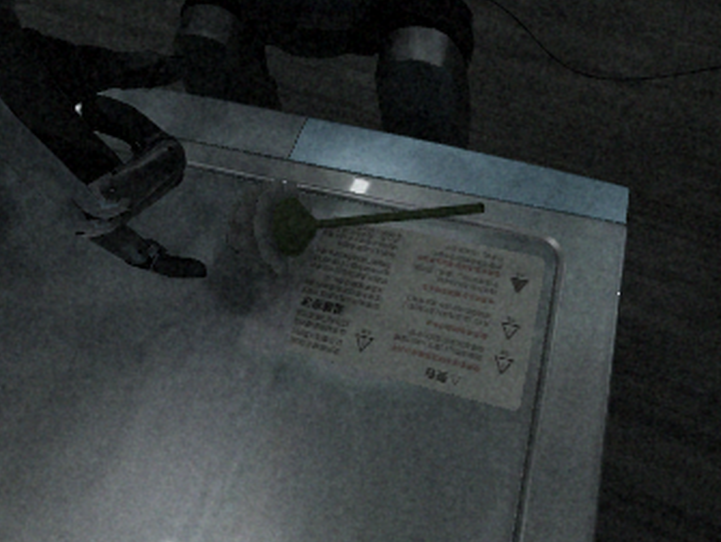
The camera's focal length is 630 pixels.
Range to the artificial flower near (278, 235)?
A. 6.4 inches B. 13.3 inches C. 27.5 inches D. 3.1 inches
B

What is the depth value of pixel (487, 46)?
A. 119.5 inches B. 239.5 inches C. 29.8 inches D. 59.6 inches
D

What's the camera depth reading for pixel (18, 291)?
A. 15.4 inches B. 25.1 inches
A

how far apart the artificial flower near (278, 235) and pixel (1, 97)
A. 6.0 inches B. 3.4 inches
A

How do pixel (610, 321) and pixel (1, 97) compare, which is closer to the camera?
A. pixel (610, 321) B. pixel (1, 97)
B

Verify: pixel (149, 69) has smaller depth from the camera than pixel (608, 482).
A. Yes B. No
A

